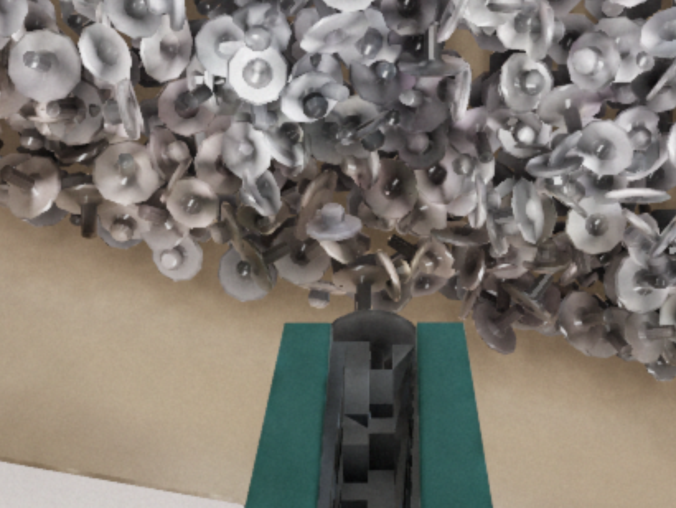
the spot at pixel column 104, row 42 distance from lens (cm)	13
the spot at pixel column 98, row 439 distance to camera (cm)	14
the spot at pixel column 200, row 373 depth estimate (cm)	15
